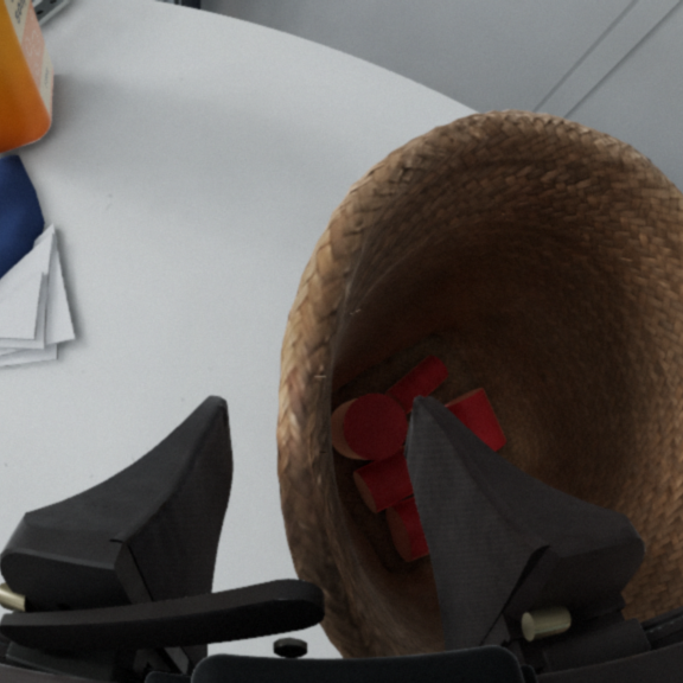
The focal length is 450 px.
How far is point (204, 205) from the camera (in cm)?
36.4
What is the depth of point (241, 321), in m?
0.348
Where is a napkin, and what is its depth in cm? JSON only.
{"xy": [13, 324], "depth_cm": 29.1}
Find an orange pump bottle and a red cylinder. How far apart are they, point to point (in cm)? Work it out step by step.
Orange pump bottle: pixel (5, 103), depth ≈ 27.2 cm
Red cylinder: pixel (355, 425), depth ≈ 29.4 cm
Gap in the image plane ≈ 39.3 cm
Depth gap = 29.4 − 27.2 = 2.2 cm
Total distance = √(gap in the image plane² + depth gap²) = √(39.3² + 2.2²) = 39.4 cm
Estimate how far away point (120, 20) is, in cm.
39.6
